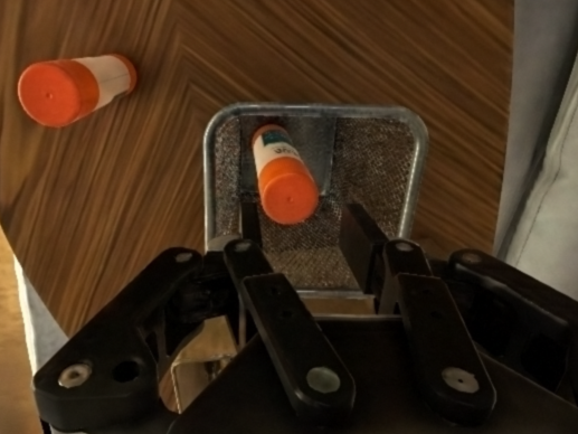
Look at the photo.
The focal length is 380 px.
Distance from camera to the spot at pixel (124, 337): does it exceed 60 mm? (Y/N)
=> Y
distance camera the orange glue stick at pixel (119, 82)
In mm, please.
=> 207 mm
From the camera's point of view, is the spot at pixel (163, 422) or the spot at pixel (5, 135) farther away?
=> the spot at pixel (5, 135)
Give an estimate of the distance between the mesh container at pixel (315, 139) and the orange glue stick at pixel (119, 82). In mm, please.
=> 139 mm
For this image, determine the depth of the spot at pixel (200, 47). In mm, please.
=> 245 mm
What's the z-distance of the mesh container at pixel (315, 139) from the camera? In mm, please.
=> 281 mm
